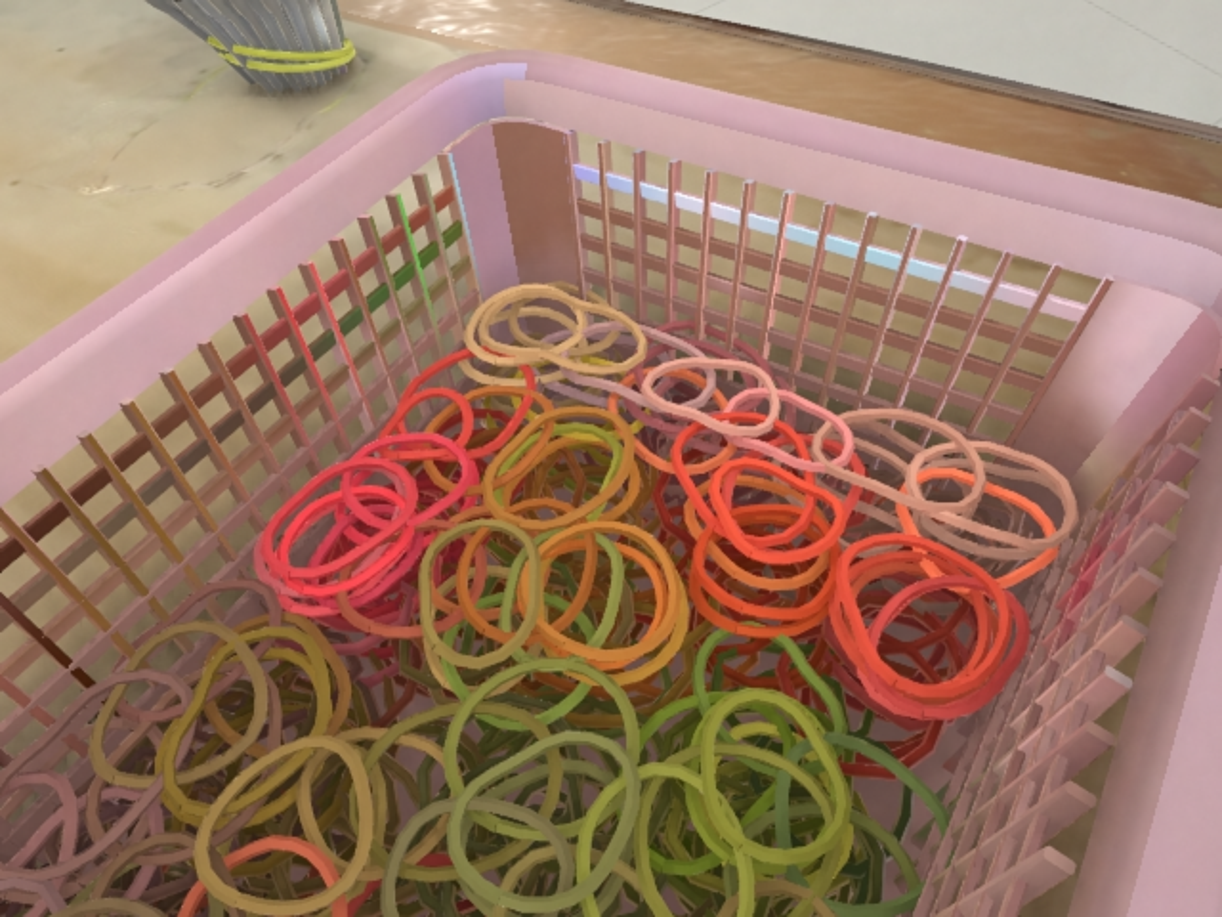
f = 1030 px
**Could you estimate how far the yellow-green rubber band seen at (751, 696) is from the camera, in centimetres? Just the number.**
15.3

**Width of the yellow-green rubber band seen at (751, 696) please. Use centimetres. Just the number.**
2.0

